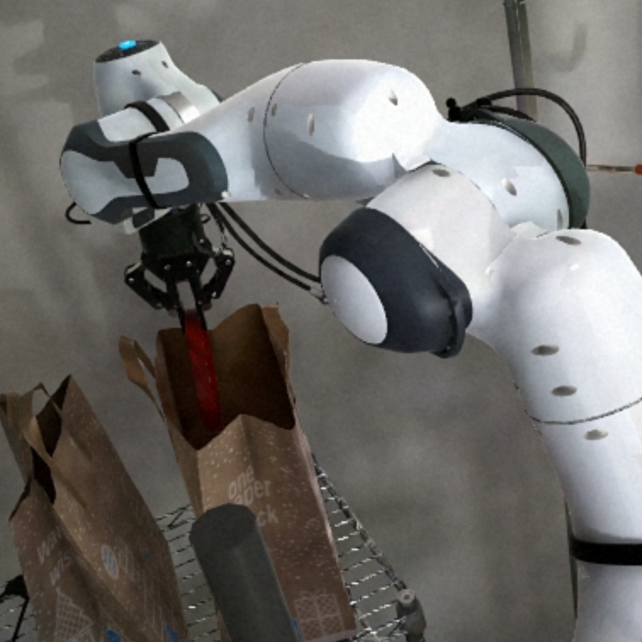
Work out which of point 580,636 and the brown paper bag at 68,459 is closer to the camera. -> Point 580,636.
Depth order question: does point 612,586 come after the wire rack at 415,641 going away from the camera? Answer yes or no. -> No.
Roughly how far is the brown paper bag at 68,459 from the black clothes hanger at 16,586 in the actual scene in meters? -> About 0.39 meters.
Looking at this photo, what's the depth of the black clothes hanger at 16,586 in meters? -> About 1.49 meters.
